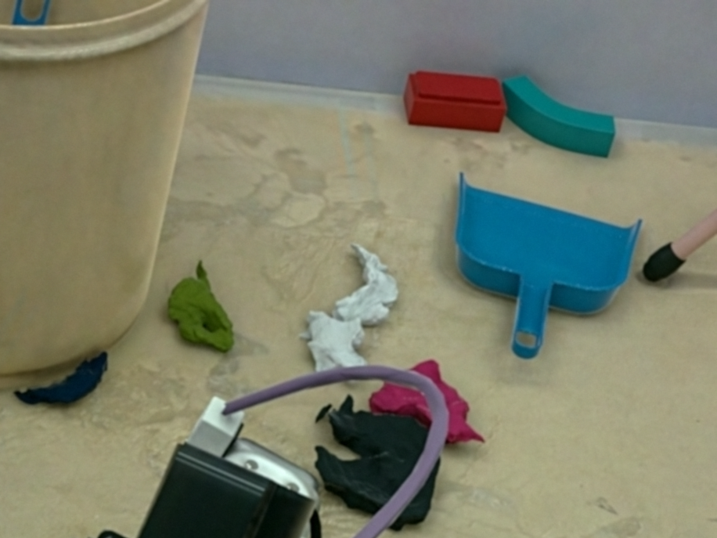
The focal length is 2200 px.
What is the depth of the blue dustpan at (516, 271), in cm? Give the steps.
Real size ≈ 9.8 cm
Opposite edges: (456, 256), (613, 297)
Size in pixels = √((613 − 456)² + (297 − 256)²) = 162 px
Distance from the camera = focal length × real size ÷ size in pixels = 2200 × 9.8 ÷ 162 = 133.1 cm
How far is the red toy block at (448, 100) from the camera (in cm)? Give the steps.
Real size ≈ 6.9 cm
Opposite edges: (403, 97), (505, 106)
Size in pixels = √((505 − 403)² + (106 − 97)²) = 102 px
Distance from the camera = focal length × real size ÷ size in pixels = 2200 × 6.9 ÷ 102 = 148.8 cm
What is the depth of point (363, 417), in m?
1.228
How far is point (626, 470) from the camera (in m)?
1.249
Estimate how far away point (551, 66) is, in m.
1.489
